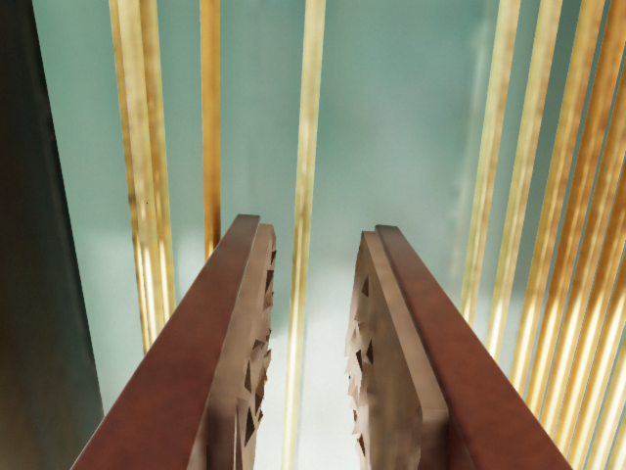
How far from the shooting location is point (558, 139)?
0.061 metres

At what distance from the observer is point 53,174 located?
0.067m

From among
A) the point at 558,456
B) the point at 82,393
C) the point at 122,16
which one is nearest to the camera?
the point at 558,456

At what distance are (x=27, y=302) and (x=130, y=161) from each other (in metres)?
0.024

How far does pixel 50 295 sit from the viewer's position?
0.221 feet

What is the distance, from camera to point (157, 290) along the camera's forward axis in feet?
0.232

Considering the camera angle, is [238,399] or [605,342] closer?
[238,399]

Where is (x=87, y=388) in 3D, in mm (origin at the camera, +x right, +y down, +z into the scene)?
(-39, 26, 79)

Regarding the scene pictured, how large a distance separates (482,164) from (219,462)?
0.160 ft

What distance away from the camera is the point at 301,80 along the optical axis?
0.199 feet

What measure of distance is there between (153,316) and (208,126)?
0.031 metres

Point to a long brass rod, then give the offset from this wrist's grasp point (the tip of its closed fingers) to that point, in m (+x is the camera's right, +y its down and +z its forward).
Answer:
(154, 117), offset (-0.022, -0.025, -0.010)

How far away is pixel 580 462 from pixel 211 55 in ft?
0.286

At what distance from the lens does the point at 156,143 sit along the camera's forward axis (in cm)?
6.4

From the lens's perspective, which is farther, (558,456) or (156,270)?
(156,270)

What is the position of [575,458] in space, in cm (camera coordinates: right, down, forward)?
(4.5, 3.8, 7.8)

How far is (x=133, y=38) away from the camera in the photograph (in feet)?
0.189

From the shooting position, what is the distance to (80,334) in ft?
0.249
